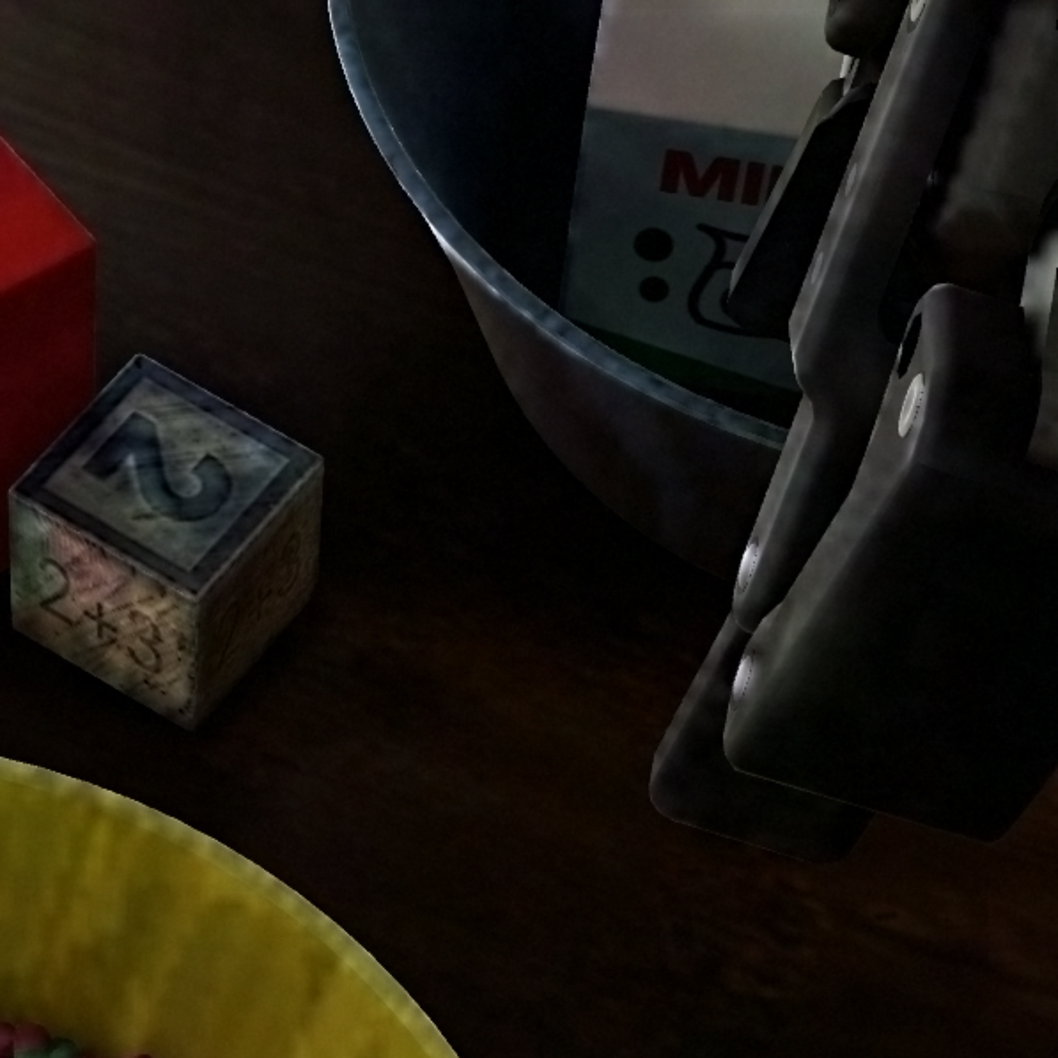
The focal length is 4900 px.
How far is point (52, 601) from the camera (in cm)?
64.8
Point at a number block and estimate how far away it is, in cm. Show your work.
Position in the image: (192, 530)
Edge pixels: (86, 671), (239, 409)
Span in pixels = √((239 − 86)² + (671 − 409)²) = 303 px
Real span ≈ 4.1 cm
Depth = focal length × real span / span in pixels = 4900 × 4.1 / 303 = 66.3 cm
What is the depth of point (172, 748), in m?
0.650
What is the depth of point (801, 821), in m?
0.491
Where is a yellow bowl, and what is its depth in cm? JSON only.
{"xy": [261, 972], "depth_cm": 56.2}
